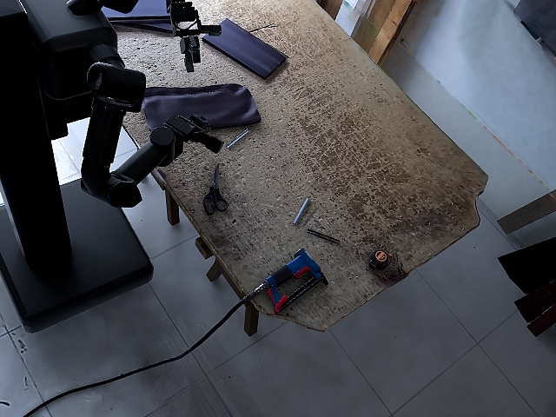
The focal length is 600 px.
- distance the dark rectangular slab at x=256, y=49 to the black tape measure at x=379, y=261: 1.05 m
- distance camera to the black tape measure at x=379, y=261: 1.99 m
- z offset the dark rectangular slab at x=256, y=49 from the blue staple gun at x=297, y=268: 0.54 m
- the black air hose at x=125, y=375 depth from viewpoint: 2.41 m
